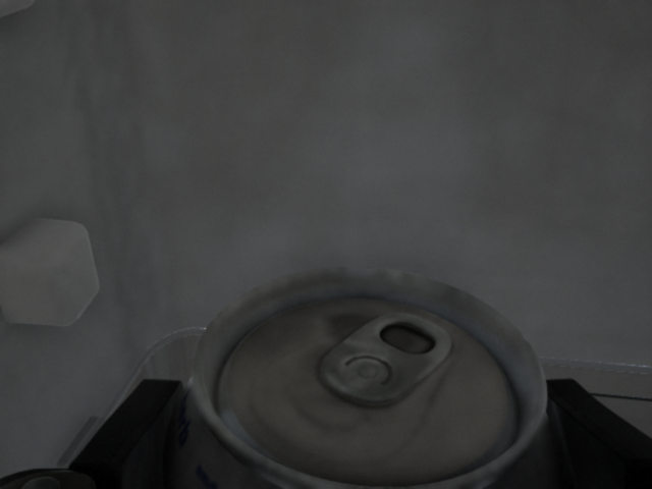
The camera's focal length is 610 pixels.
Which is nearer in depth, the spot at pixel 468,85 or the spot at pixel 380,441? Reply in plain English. The spot at pixel 380,441 sits closer.
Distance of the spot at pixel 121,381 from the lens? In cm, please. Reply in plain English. 18.1 cm.
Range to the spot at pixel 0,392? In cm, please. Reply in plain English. Looks like 13.0 cm.
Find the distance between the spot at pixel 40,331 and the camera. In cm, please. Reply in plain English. It's about 14.0 cm away.
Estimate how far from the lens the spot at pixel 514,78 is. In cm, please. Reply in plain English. About 13.9 cm from the camera.
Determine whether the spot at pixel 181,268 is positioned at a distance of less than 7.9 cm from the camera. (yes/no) No
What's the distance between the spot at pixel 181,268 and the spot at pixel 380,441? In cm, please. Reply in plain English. It's about 10.6 cm.
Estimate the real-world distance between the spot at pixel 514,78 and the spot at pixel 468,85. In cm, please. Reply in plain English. I'd say 1.0 cm.
